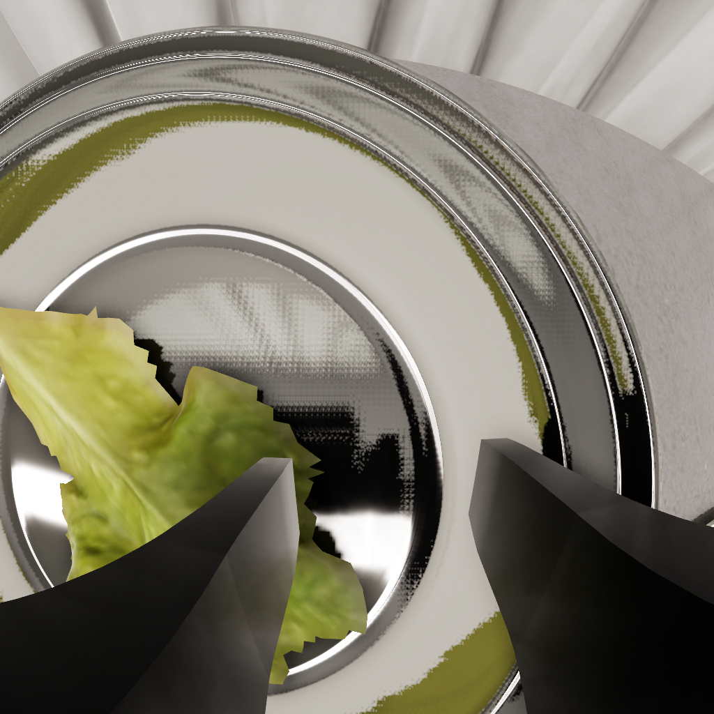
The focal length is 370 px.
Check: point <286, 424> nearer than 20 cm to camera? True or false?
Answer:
True
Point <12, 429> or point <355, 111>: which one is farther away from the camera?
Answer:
Point <12, 429>
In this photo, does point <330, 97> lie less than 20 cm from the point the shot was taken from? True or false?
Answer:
True
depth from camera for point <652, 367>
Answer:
21.4 cm
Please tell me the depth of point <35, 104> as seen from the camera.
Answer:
6.4 cm
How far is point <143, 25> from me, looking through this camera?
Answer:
18.9 cm
